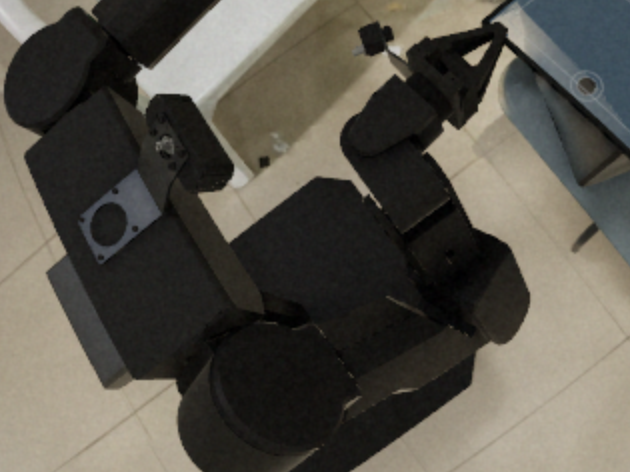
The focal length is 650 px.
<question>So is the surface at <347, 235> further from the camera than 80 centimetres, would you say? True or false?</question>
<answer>True</answer>
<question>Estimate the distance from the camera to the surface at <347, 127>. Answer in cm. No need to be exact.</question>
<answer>61 centimetres</answer>
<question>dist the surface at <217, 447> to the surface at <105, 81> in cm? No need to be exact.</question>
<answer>38 centimetres</answer>
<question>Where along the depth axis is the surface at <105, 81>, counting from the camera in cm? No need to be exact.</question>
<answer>65 centimetres</answer>
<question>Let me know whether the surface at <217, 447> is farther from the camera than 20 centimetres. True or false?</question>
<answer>True</answer>
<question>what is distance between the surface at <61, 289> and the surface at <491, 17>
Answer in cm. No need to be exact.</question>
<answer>55 centimetres</answer>
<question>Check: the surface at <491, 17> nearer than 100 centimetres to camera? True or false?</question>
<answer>True</answer>
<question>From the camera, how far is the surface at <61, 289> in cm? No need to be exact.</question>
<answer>71 centimetres</answer>
